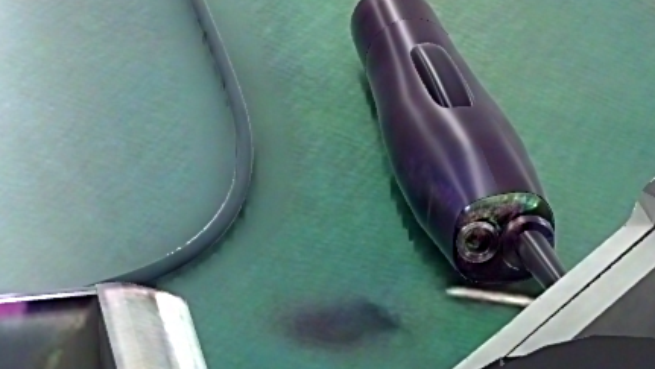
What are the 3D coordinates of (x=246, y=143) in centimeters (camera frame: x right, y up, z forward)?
(-3.0, 1.5, 123.6)

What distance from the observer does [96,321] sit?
2.670 ft

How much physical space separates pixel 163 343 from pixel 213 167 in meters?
0.445

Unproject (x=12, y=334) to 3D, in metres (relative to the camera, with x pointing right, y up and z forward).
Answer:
(-0.076, -0.036, 0.811)

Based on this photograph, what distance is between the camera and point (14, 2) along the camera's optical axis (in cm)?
137.8

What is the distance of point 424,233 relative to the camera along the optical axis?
1182mm

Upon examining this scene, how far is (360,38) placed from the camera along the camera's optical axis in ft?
4.207

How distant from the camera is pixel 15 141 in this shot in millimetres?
1254

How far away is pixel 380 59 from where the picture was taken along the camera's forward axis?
4.099 ft

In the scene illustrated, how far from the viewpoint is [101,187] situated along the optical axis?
121.8 cm

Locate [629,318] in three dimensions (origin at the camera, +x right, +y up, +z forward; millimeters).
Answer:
(41, -18, 454)

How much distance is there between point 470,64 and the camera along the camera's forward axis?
1.316m

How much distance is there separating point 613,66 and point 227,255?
22.0 cm

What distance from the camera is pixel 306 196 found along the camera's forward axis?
3.968ft
